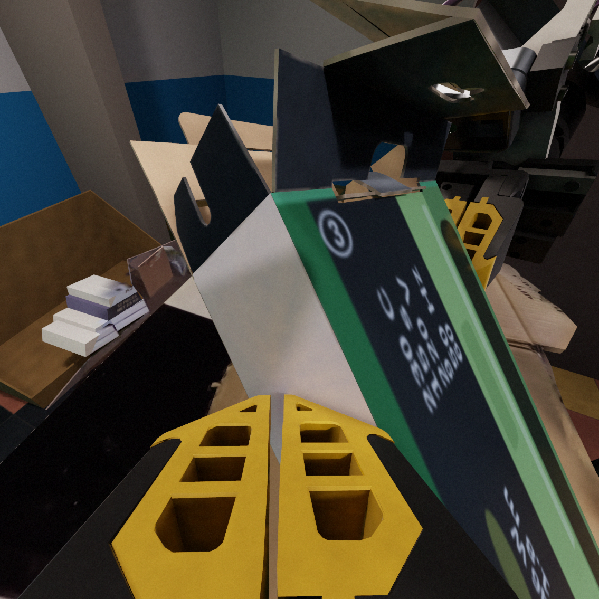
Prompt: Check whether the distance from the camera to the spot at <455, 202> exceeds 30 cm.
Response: No.

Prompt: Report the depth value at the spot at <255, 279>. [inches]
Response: 3 in.

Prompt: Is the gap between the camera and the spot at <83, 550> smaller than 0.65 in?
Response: No.

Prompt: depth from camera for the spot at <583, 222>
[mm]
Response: 1007 mm.

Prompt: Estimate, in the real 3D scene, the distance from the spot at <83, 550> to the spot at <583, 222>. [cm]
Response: 147 cm.

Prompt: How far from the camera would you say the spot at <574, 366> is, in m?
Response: 1.37 m.

